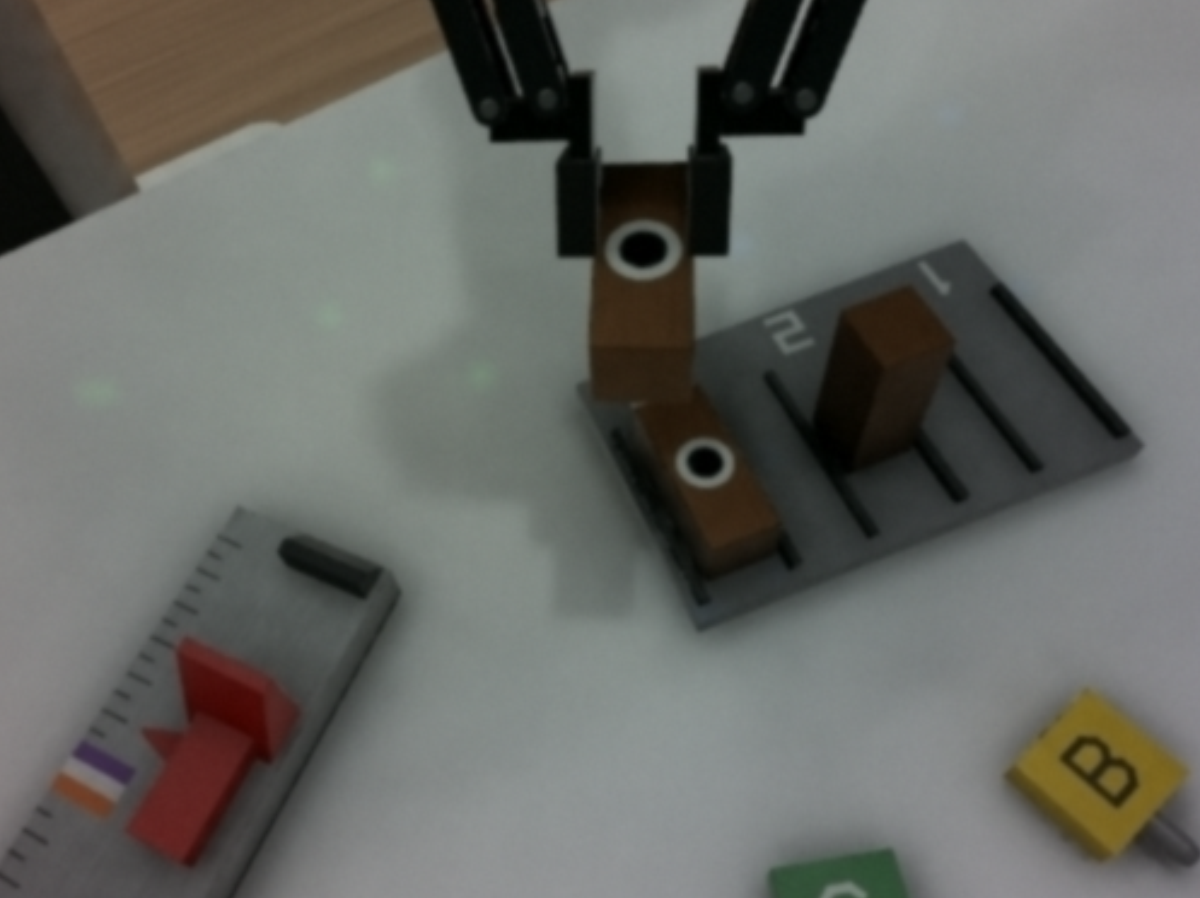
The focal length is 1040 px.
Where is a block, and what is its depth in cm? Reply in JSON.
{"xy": [648, 223], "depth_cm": 19.4}
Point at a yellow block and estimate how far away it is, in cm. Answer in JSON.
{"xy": [1056, 773], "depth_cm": 22.1}
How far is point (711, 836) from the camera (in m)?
0.232
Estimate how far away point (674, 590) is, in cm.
26.4
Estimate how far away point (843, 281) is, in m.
0.310
